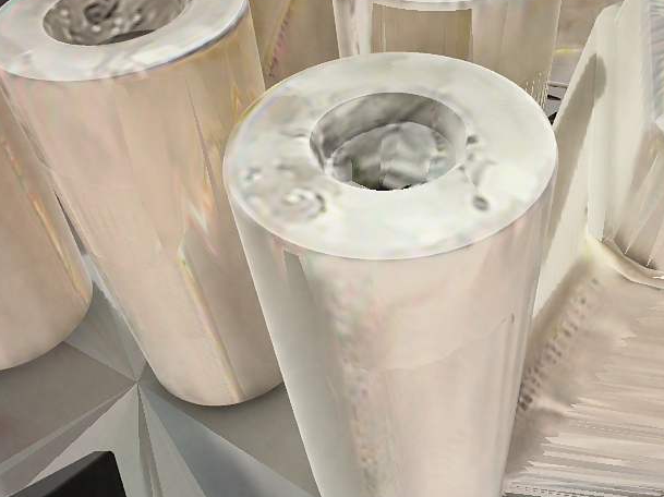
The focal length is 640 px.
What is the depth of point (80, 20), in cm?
24.9
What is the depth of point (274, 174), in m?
0.165
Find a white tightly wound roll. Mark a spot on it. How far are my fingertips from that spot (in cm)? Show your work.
Where the fingertips would meet: pixel (411, 480), depth ~ 10.9 cm
White tightly wound roll: pixel (373, 209), depth ~ 15.6 cm
Forward = object depth - fingertip depth = 15.6 - 10.9 = 4.7 cm
Right of the fingertips ~ -0.8 cm
Down from the fingertips ~ -5.3 cm
Total distance = sqrt(forward**2 + right**2 + down**2) = sqrt(4.7**2 + (-0.8)**2 + (-5.3)**2) = 7.1 cm
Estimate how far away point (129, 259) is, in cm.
26.6
